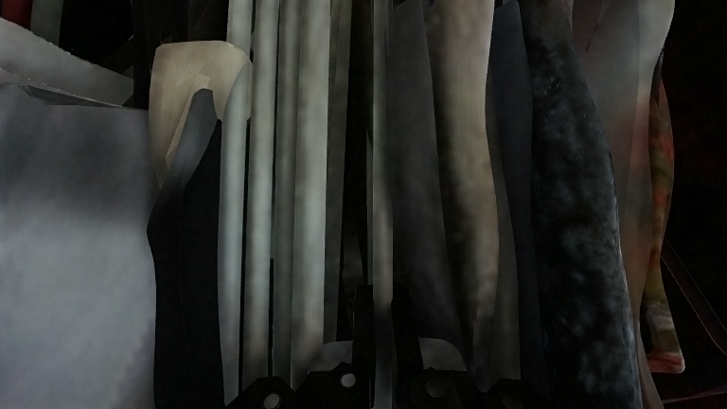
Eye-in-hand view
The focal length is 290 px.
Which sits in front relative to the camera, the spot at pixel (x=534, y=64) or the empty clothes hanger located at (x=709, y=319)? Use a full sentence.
Of the two, the spot at pixel (x=534, y=64) and the empty clothes hanger located at (x=709, y=319), the one nearest the camera is the spot at pixel (x=534, y=64).

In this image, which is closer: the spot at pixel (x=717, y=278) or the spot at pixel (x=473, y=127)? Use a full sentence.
Between the spot at pixel (x=717, y=278) and the spot at pixel (x=473, y=127), the lens is nearest to the spot at pixel (x=473, y=127).

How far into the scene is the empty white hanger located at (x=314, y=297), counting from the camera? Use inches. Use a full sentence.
The empty white hanger located at (x=314, y=297) appears at a camera distance of 3.5 in.

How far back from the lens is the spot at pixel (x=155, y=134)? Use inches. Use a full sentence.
Looking through the camera, the spot at pixel (x=155, y=134) is about 3.3 in away.

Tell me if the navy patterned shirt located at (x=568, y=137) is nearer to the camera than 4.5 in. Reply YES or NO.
YES.

